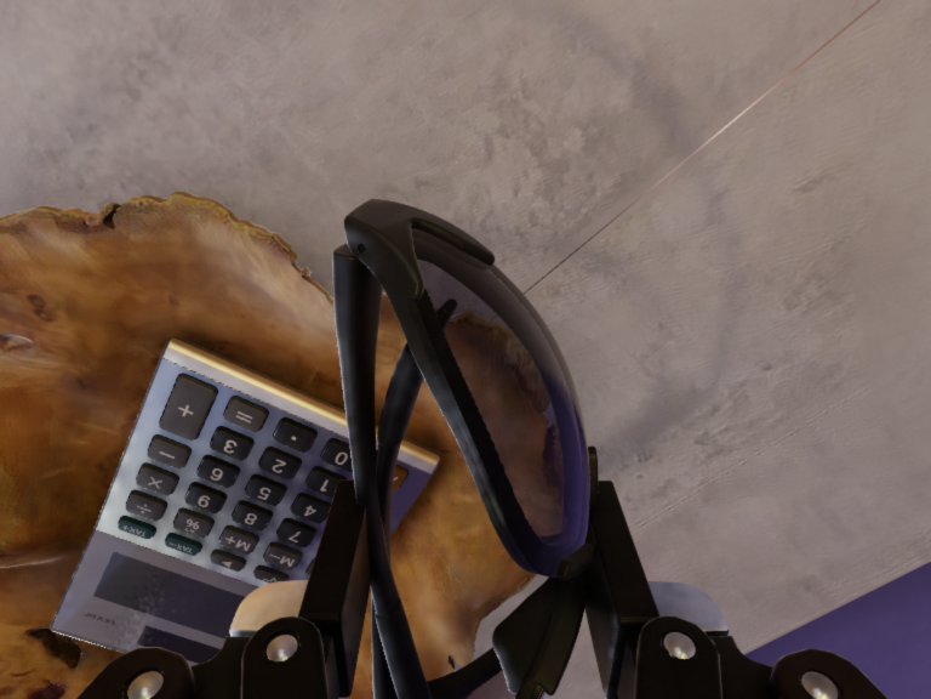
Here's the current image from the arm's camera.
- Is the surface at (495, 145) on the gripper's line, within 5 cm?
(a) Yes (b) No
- b
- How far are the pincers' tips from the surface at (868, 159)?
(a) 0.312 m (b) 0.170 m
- b
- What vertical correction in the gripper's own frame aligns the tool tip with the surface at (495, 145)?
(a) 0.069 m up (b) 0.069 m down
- a
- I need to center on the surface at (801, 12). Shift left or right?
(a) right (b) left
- a
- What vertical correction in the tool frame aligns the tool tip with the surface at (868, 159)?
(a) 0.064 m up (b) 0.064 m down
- a
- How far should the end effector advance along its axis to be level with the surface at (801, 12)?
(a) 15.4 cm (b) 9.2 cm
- b
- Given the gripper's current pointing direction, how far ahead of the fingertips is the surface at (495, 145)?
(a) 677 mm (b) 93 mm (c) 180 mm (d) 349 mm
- b
